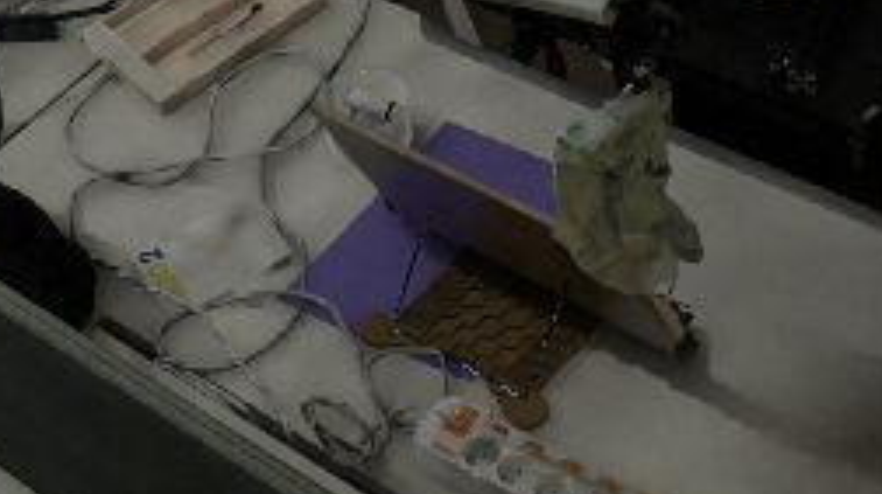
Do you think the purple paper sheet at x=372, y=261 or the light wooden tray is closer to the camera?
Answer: The purple paper sheet.
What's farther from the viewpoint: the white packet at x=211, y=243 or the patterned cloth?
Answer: The white packet.
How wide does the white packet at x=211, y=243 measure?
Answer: 0.16 m.
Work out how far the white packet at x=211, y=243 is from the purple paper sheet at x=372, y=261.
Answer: 0.20 m.
